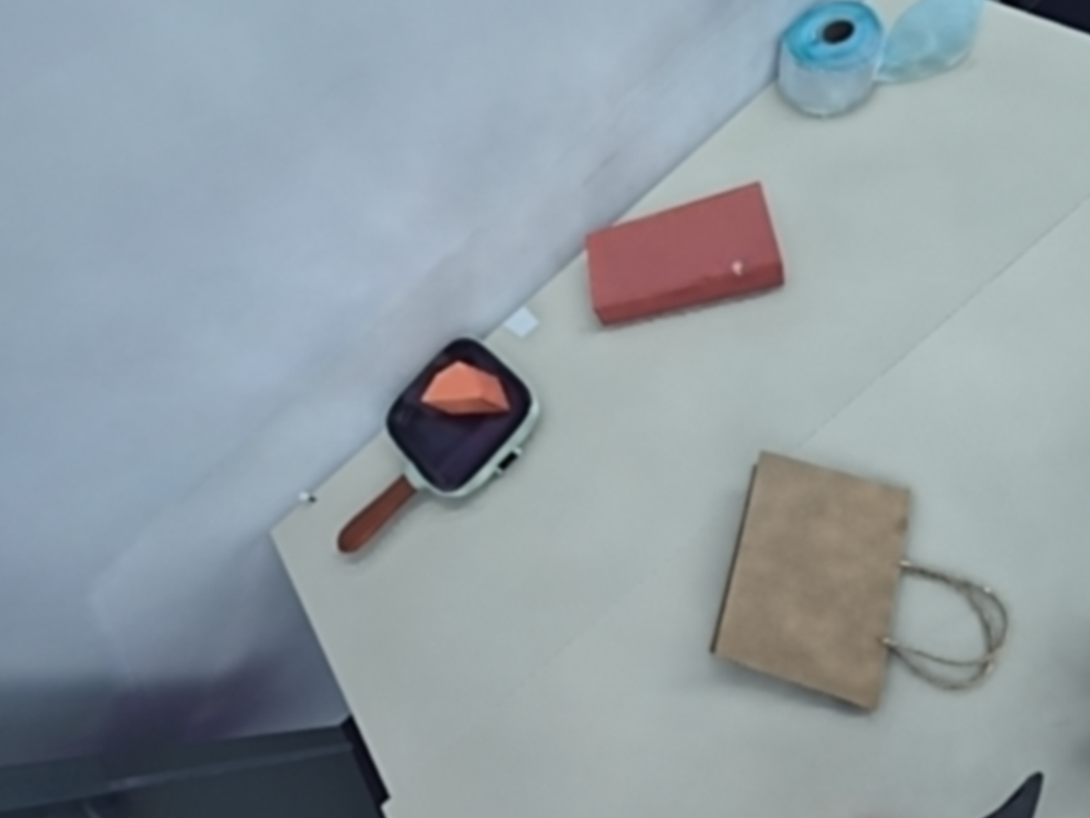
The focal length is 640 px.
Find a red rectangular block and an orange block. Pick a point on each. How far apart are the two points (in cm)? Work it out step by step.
Red rectangular block: pixel (715, 246), depth ≈ 77.7 cm
Orange block: pixel (484, 393), depth ≈ 80.2 cm
Gap in the image plane ≈ 33.4 cm
Depth gap = 80.2 - 77.7 = 2.5 cm
Distance = sqrt(gap in the image plane^2 + depth gap^2) = sqrt(33.4^2 + 2.5^2) = 33.5 cm
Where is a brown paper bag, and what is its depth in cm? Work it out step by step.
Location: (807, 548)
Edge pixels: (840, 699), (897, 487)
Apparent size = sqrt((897 - 840)^2 + (699 - 487)^2) = 220 px
True size ≈ 20.7 cm
Depth = focal length * true size / apparent size = 640 * 20.7 / 220 = 60.2 cm
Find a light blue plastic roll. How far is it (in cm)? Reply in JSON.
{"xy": [827, 60], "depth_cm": 80.4}
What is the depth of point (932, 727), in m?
0.571
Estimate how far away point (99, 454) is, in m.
0.689
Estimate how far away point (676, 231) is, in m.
0.806
